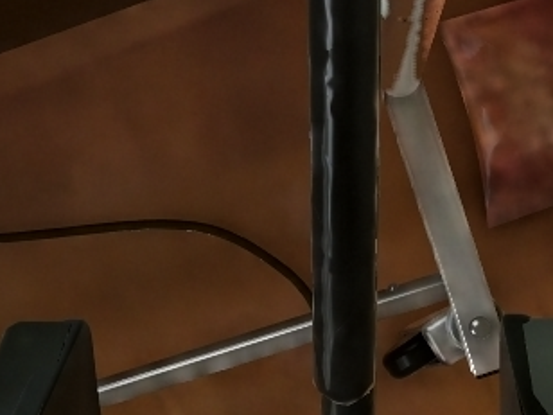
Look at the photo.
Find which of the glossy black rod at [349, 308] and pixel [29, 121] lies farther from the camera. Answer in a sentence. Depth comparison of the glossy black rod at [349, 308] and pixel [29, 121]: the farther is pixel [29, 121].
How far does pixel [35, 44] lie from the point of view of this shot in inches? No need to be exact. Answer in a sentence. The z-distance from the camera to pixel [35, 44] is 35 inches.
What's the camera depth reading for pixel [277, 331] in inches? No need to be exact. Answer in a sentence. Pixel [277, 331] is at a depth of 30 inches.
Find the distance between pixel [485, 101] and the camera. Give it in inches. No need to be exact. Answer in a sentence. The estimated depth of pixel [485, 101] from the camera is 33 inches.
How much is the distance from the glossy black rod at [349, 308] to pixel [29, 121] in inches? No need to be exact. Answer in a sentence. Pixel [29, 121] lies at a distance from the glossy black rod at [349, 308] of about 31 inches.
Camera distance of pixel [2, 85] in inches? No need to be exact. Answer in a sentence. Pixel [2, 85] appears at a camera distance of 35 inches.
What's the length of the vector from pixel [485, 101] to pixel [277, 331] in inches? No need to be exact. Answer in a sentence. In the real scene, pixel [485, 101] and pixel [277, 331] are separated by 8 inches, point to point.
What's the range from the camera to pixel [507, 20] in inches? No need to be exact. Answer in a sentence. Relative to the camera, pixel [507, 20] sits at a depth of 33 inches.
